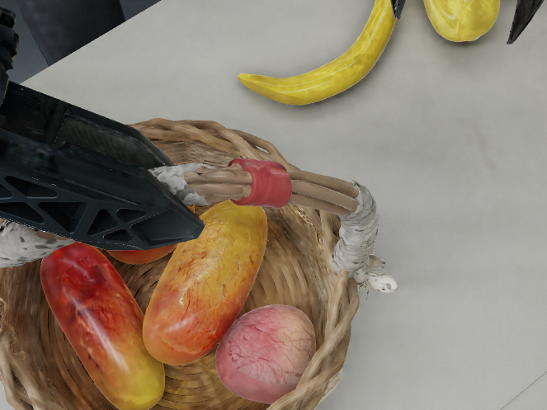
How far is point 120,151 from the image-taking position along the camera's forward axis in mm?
239

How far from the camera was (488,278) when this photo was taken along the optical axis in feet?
1.75

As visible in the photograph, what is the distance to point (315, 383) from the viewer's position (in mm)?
371

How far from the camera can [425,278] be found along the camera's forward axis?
53.0cm

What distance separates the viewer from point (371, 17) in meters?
0.57

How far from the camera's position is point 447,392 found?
50.6 cm

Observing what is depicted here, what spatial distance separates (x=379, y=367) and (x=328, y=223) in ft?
0.51

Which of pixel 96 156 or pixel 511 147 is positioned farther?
pixel 511 147

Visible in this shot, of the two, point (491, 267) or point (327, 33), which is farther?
point (327, 33)

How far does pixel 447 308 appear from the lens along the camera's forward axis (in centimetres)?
52.4

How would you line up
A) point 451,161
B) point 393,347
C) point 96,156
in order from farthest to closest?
point 451,161, point 393,347, point 96,156

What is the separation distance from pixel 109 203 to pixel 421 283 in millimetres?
355

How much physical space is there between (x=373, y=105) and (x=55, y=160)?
0.39m

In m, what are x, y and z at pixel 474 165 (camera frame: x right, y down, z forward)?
(0.152, -0.030, 0.559)

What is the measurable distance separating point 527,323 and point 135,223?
1.233ft

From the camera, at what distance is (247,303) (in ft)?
1.57

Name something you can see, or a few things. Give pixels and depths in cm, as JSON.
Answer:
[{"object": "yellow red mango", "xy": [212, 299], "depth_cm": 42.0}, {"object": "yellow banana", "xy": [346, 76], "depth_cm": 55.2}]

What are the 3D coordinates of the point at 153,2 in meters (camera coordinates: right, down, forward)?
(-0.241, -0.409, 1.482)
